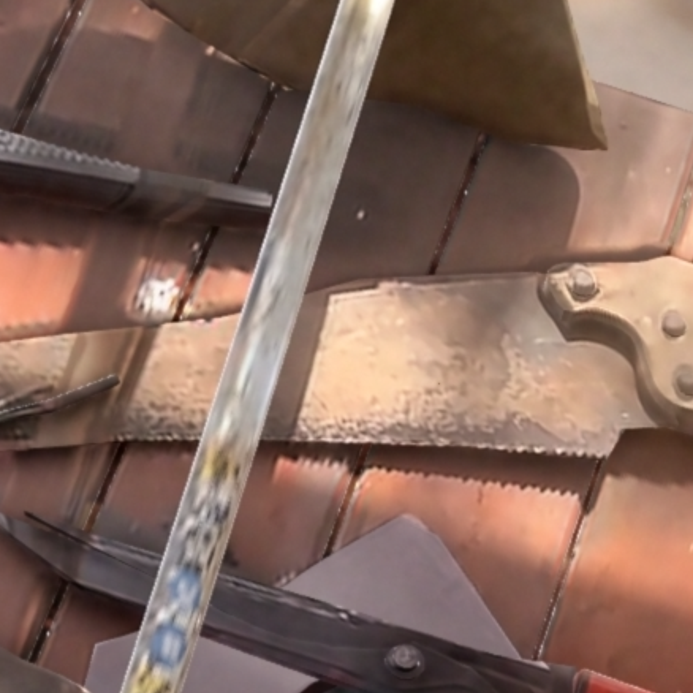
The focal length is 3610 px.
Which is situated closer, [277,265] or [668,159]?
[277,265]

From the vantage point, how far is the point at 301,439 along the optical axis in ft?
5.68

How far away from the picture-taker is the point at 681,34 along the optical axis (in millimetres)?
3019

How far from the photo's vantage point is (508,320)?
1783 millimetres

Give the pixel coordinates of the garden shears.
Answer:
(432, 682)

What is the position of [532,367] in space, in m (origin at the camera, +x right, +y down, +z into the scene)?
(0.091, 0.010, 1.768)

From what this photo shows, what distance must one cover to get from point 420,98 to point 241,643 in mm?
356

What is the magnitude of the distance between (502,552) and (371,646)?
0.360 ft

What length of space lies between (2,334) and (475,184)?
10.38 inches

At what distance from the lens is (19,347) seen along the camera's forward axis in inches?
68.52

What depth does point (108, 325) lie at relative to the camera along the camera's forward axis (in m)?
1.77

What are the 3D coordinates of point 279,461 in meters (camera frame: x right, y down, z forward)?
(-0.032, 0.055, 1.741)

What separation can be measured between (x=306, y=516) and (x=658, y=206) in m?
0.27

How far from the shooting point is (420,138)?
6.127 ft

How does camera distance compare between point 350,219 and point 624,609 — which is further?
point 350,219

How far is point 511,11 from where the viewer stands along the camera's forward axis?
1815 mm

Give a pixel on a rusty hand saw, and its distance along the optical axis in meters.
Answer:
(527, 348), 1.774 meters

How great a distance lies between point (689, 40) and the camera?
9.896 feet

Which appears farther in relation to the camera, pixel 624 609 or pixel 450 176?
pixel 450 176
